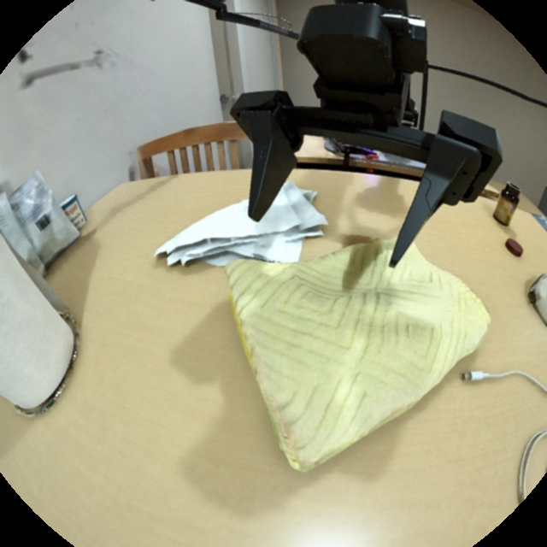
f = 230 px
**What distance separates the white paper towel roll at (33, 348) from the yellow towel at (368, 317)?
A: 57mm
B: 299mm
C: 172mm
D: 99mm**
B

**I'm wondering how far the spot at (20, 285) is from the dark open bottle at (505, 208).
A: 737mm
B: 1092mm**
A

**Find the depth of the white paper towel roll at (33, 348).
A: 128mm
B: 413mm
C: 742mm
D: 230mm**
A

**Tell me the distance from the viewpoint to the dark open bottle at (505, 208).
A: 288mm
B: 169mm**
A

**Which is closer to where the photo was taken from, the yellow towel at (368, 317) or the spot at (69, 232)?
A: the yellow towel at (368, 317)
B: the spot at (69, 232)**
A

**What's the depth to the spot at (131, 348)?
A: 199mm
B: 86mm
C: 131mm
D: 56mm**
A

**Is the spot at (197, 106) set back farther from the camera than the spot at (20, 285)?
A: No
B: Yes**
B

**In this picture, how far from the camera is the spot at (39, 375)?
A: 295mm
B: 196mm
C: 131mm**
C

